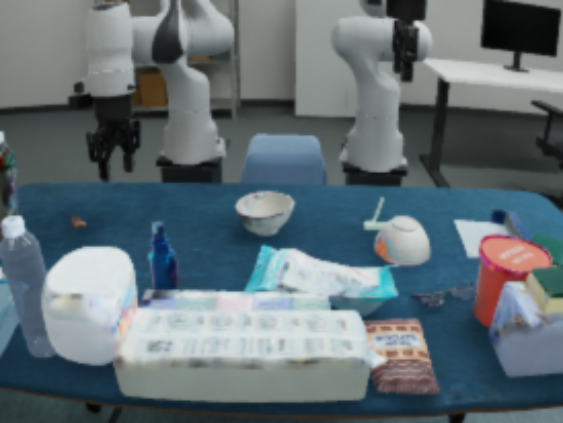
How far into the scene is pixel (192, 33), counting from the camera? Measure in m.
1.200 metres.
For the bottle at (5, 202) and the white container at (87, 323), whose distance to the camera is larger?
The bottle.
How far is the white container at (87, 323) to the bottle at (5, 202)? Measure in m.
0.474 metres.
